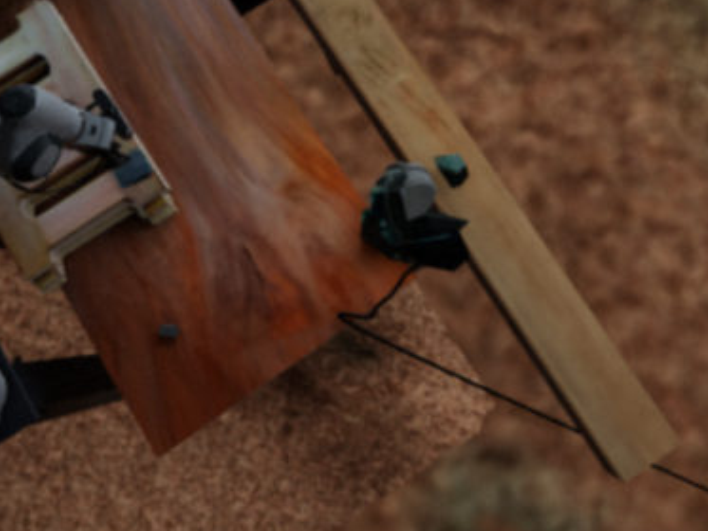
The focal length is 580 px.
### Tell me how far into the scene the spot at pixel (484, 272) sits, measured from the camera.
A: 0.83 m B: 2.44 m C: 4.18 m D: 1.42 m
D

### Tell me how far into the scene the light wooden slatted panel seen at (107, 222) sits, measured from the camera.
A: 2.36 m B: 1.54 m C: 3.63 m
B

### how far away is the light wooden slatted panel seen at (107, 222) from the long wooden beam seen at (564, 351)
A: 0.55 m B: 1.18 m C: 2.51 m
B

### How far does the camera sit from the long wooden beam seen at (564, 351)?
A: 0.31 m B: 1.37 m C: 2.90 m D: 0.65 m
B

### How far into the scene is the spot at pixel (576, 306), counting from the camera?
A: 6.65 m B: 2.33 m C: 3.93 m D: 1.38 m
D

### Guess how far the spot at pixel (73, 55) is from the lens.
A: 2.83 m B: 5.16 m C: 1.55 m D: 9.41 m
C

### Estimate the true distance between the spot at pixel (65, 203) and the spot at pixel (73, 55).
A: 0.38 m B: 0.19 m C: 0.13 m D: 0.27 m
A

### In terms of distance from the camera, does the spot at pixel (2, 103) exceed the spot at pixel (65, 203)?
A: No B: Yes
A

